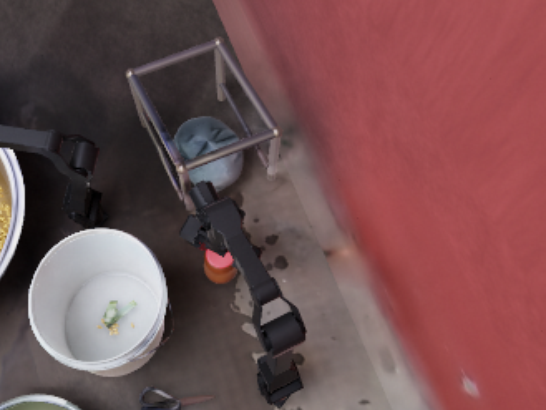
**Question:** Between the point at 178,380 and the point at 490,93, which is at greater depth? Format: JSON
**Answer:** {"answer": "point at 178,380"}

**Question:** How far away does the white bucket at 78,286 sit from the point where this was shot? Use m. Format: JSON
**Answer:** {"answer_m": 1.53}

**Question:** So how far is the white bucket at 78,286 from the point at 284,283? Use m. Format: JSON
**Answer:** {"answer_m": 0.52}

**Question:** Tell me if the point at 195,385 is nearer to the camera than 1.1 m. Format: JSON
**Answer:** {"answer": false}

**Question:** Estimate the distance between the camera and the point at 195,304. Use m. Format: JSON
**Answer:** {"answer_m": 1.57}

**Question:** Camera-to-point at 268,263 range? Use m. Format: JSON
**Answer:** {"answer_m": 1.63}

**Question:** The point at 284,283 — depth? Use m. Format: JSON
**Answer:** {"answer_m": 1.62}

